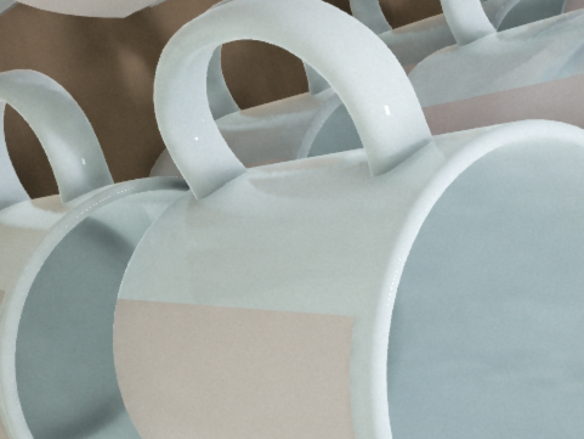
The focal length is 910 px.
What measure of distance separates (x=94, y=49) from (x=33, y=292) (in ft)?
0.283

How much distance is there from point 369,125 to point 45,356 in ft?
0.594

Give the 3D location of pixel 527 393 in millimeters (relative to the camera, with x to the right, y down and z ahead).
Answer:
(54, 39, 206)

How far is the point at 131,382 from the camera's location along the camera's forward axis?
20.3 cm

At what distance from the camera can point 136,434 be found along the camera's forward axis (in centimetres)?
28.3

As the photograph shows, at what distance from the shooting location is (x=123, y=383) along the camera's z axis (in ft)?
0.680

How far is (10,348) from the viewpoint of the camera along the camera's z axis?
0.199 meters

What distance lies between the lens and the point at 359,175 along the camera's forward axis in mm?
160

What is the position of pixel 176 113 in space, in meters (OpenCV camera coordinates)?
(-0.026, -0.023, 0.202)

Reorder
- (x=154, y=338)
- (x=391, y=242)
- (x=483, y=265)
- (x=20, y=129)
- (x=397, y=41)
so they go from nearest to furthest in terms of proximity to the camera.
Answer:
(x=391, y=242), (x=154, y=338), (x=483, y=265), (x=20, y=129), (x=397, y=41)

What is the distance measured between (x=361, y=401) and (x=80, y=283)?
18.7 cm

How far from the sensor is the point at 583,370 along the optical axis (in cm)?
19.6

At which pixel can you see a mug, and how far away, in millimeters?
(536, 299), 207 millimeters

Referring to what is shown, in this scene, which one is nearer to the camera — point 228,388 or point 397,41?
point 228,388

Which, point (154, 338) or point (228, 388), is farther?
point (154, 338)

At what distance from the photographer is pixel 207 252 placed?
18.4 centimetres

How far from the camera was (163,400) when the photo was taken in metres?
0.191

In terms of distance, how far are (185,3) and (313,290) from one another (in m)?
0.215
